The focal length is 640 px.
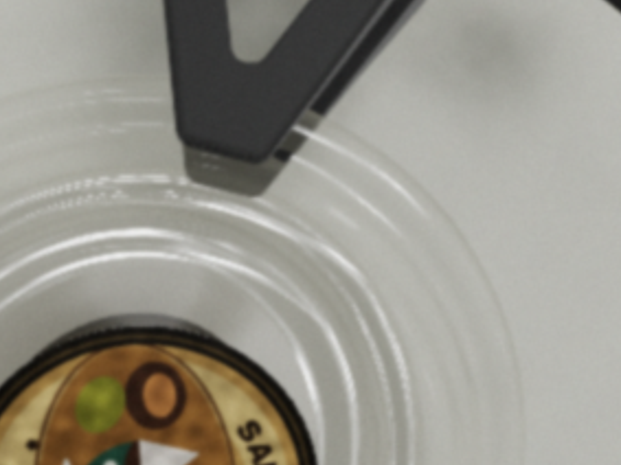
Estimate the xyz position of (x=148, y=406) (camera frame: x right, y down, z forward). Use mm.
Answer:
(-29, 31, 122)

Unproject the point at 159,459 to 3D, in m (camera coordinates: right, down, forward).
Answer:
(-0.027, 0.041, 0.123)

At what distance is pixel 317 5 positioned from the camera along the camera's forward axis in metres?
0.105

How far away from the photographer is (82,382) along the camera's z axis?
4.75 inches

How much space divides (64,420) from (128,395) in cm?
1.2

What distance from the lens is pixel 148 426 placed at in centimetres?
12.2

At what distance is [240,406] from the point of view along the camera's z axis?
122 mm

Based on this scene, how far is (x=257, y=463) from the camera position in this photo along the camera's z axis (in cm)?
12.4

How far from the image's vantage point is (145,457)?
4.85 inches

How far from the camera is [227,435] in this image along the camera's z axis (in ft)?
0.403

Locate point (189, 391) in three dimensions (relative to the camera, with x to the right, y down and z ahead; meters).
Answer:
(-0.021, 0.028, 0.121)

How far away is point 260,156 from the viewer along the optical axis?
10.3cm

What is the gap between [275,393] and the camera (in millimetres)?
122
